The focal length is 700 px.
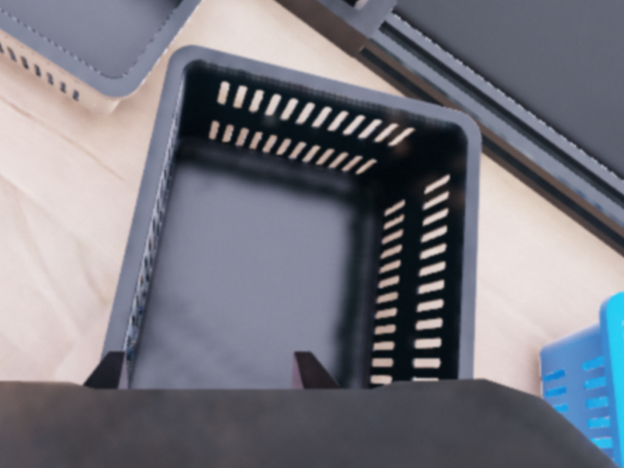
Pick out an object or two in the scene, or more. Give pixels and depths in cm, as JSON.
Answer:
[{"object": "black basket", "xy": [250, 238], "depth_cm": 28.8}]

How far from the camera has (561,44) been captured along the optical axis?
13.82 inches

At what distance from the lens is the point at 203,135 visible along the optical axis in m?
0.283

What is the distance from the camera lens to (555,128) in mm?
340

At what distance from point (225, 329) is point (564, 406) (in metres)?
0.142

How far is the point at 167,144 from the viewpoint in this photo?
224 millimetres

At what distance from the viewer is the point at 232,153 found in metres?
0.293

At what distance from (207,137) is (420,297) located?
0.337 ft

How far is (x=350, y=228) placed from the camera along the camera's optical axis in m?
0.304

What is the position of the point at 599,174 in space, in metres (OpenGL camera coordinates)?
(0.123, 0.028, -0.329)

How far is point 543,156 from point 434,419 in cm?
29.9

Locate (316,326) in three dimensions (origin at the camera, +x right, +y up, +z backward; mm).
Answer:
(0, -35, -290)

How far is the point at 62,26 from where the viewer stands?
0.921ft

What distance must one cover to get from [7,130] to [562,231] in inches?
9.77

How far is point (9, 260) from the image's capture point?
25.9 centimetres
